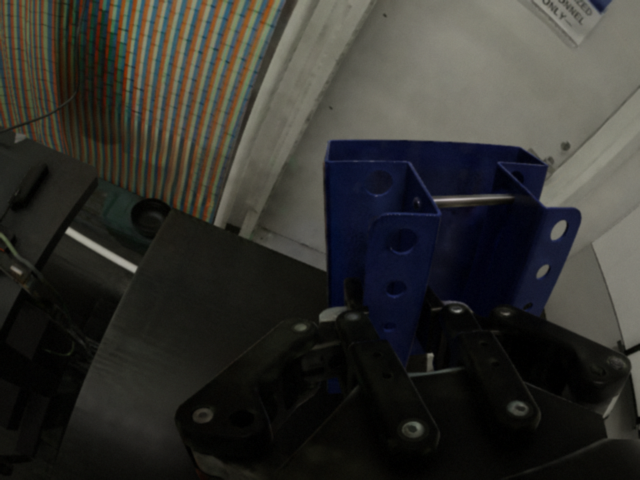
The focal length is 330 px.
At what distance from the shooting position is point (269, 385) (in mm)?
87

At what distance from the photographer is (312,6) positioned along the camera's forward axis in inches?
17.68

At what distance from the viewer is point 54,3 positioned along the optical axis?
0.596 m

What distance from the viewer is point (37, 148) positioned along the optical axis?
1.186 feet

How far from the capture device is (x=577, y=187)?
909 mm

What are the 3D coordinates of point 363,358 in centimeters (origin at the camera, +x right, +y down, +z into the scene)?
(1.1, 3.1, 8.3)

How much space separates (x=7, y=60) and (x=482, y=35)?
1657mm

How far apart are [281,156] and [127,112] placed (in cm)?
54.2

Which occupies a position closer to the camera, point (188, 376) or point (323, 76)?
point (188, 376)

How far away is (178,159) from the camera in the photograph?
1034mm

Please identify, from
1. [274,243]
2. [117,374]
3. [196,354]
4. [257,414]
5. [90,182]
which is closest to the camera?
[257,414]

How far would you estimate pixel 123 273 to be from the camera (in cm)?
116.7

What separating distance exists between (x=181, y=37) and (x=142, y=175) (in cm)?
58.6

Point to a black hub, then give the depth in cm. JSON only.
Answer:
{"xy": [23, 195], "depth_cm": 30.5}

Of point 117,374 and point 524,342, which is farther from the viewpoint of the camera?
point 117,374

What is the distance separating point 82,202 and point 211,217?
2.836 ft

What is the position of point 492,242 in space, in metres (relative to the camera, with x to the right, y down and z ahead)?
(0.087, 0.001, 0.152)

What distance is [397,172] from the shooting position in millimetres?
146
